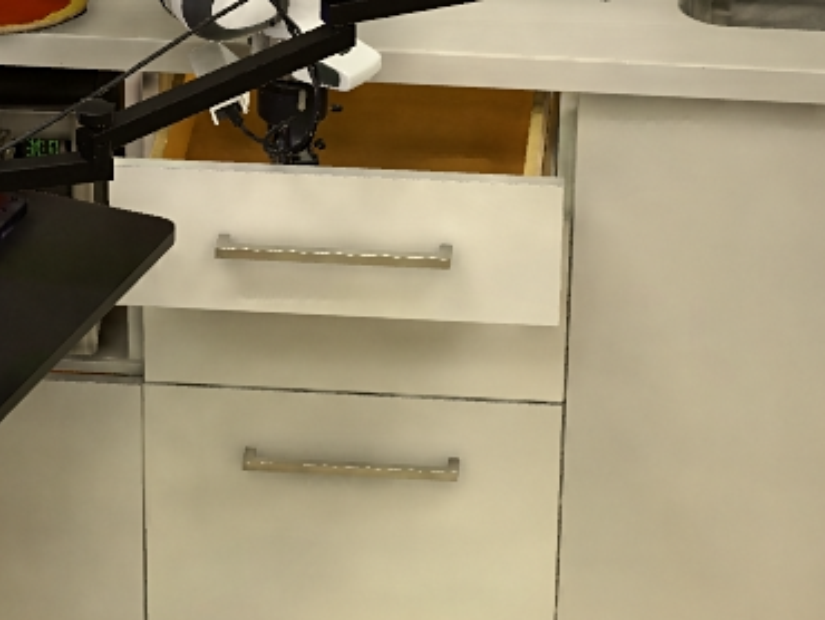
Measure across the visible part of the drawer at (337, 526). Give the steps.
True size ≈ 45.6 cm
Edge pixels: (144, 517), (556, 538)
Size in the image = sqrt((556 - 144)^2 + (538 - 517)^2) = 413 px
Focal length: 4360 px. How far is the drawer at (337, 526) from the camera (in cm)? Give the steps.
Depth = focal length * true size / size in the image = 4360 * 45.6 / 413 = 481.4 cm
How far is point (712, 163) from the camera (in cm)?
454.3
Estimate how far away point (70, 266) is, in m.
4.084
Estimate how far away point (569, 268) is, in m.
4.642
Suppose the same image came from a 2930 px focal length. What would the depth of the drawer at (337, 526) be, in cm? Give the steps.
Depth = focal length * true size / size in the image = 2930 * 45.6 / 413 = 323.5 cm
